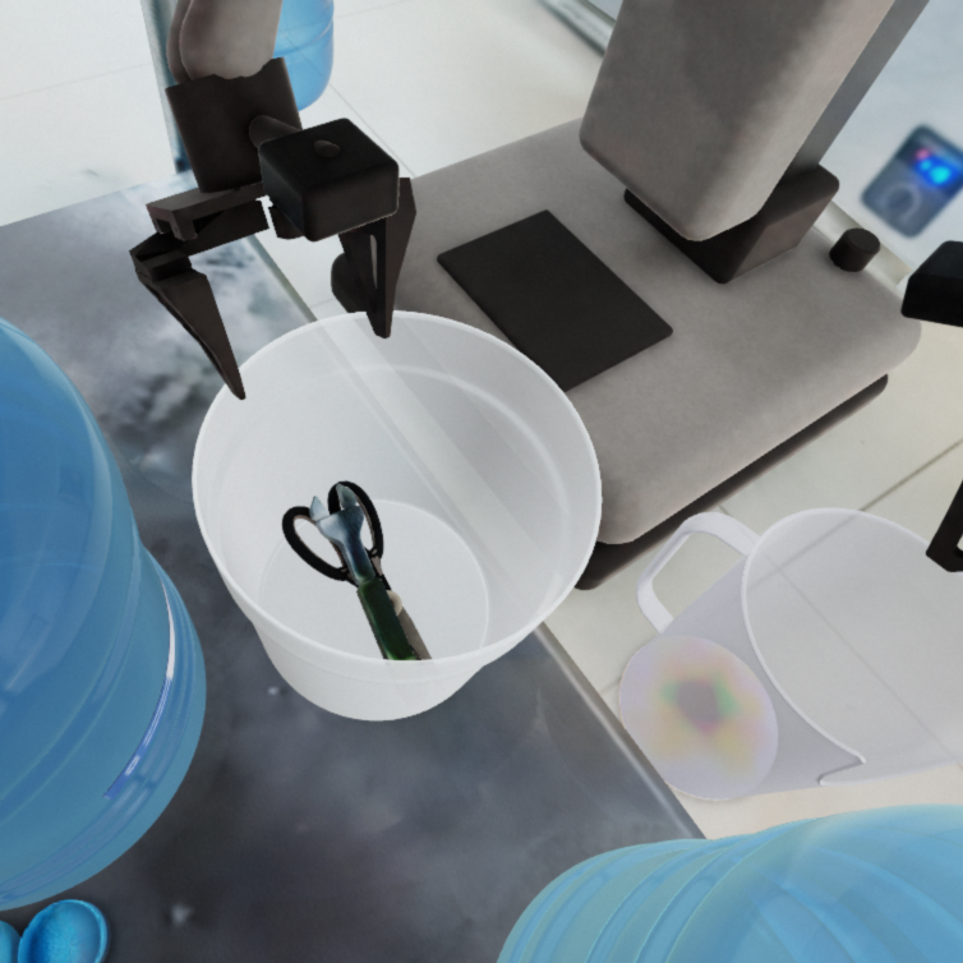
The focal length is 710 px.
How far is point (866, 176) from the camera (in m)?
1.001
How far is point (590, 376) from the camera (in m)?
0.656
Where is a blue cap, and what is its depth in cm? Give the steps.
Location: (61, 926)
Opposite edges: (20, 940), (109, 940)
Size in pixels = 109 - 20 = 89 px
Physical size ≈ 5.7 cm
Distance = focal length × physical size / size in pixels = 710 × 5.7 / 89 = 45.5 cm
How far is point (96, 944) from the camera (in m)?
0.495
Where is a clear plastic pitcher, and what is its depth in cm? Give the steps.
Location: (823, 621)
Opposite edges: (807, 509), (838, 786)
Size in pixels = √((838 - 807)² + (786 - 509)²) = 279 px
Physical size ≈ 22.6 cm
Distance = focal length × physical size / size in pixels = 710 × 22.6 / 279 = 57.5 cm
